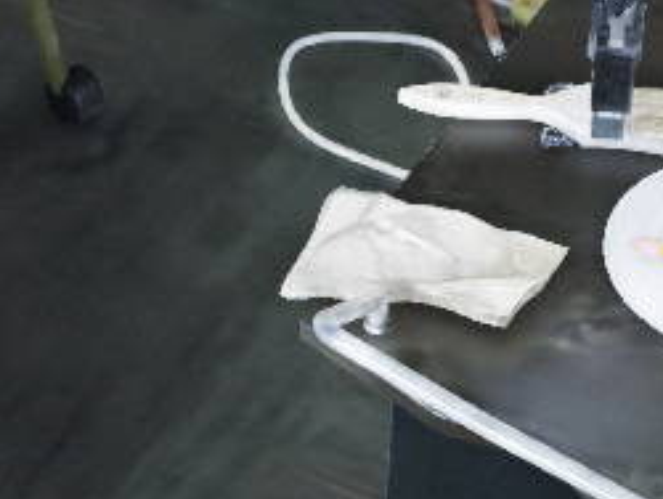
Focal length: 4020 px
[request] please estimate depth for the yellow pencil seen at <661, 248>
[reply] 2.58 m
[request] Which is the more faraway one, the crumpled paper towel seen at <422, 256> or the spot at <139, 476>?
[reply] The spot at <139, 476>
[request] The spot at <59, 367> is how far from the camera?
[reply] 3.49 m
[request] What's the distance to the spot at <181, 27> from the camera position?
[reply] 3.82 m
